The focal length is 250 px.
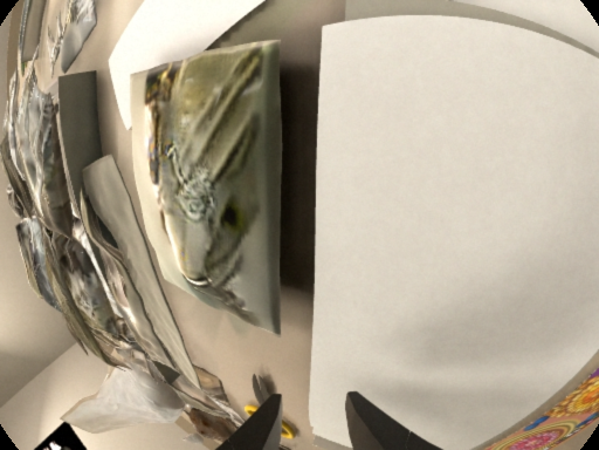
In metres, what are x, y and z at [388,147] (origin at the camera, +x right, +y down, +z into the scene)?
(0.023, -0.020, 0.058)

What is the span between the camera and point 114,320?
0.213m

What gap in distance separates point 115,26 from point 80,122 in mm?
77

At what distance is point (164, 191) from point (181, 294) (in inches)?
4.74

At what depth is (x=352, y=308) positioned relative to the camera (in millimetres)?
86

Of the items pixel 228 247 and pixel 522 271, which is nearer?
pixel 522 271

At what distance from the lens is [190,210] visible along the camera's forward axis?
3.32 inches

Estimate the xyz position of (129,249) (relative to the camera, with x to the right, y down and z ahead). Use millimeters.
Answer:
(-144, 20, 175)

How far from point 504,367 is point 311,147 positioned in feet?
0.382

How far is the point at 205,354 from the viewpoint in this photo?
21.7 centimetres

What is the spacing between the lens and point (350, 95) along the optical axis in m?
0.057

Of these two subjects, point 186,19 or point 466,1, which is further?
point 186,19

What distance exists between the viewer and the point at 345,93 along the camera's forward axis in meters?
0.057

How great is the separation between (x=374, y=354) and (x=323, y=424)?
0.405ft

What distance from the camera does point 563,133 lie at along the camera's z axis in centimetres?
3.3

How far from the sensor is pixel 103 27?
0.099 meters

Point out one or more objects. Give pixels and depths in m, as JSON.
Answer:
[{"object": "green white packet", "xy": [187, 183], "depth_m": 0.079}, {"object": "crumpled shiny packet", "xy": [38, 281], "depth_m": 0.171}]

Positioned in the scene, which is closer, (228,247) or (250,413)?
(228,247)
